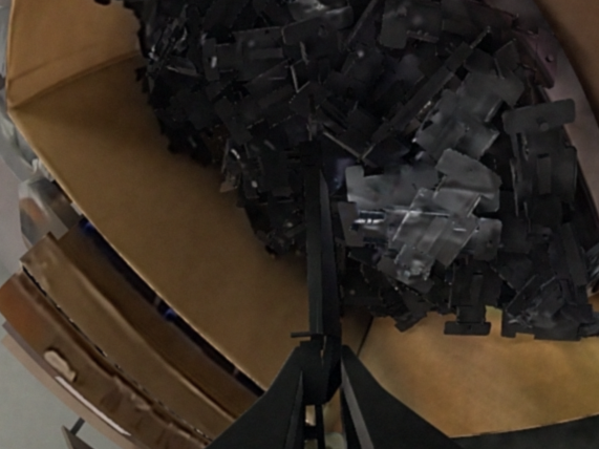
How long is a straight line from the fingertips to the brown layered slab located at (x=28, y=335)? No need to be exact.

Around 34 cm to the brown layered slab located at (x=28, y=335).

